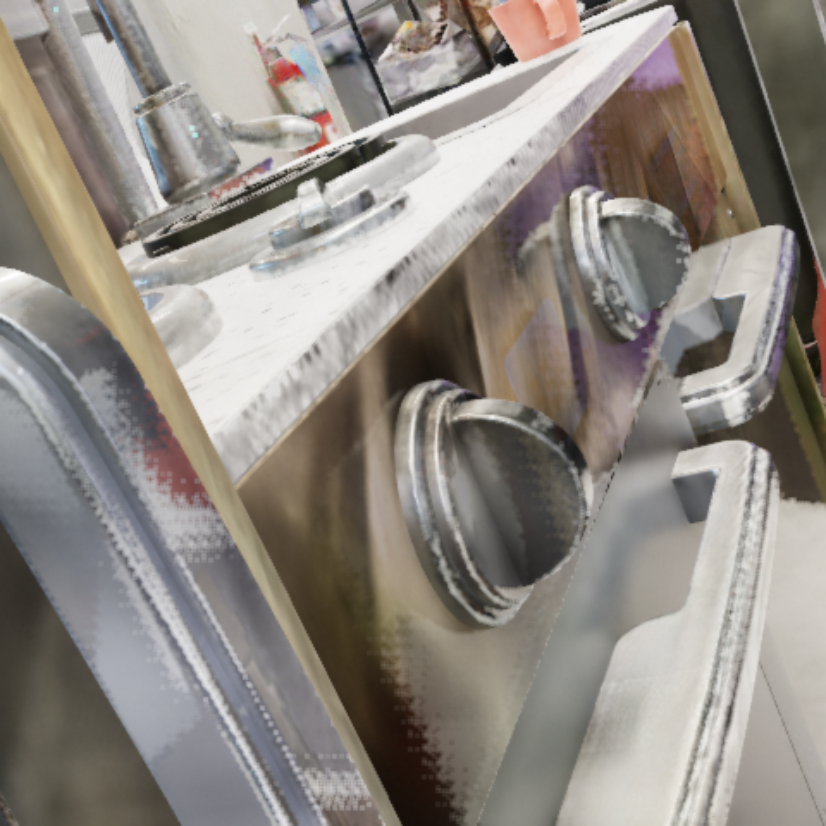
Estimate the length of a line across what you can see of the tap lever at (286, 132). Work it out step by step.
True span ≈ 5.8 cm
Endpoints: (225, 130), (321, 134)
Apparent span = √((321 − 225)² + (134 − 130)²) = 96 px
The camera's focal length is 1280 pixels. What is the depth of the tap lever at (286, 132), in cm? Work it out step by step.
Distance from the camera = focal length × true span ÷ apparent span = 1280 × 5.8 ÷ 96 = 77.3 cm
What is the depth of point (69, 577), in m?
0.14
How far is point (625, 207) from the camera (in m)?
0.43
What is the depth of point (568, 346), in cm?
39.6
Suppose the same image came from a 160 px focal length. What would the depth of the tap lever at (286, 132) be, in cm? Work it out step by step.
Distance from the camera = focal length × true span ÷ apparent span = 160 × 5.8 ÷ 96 = 9.7 cm
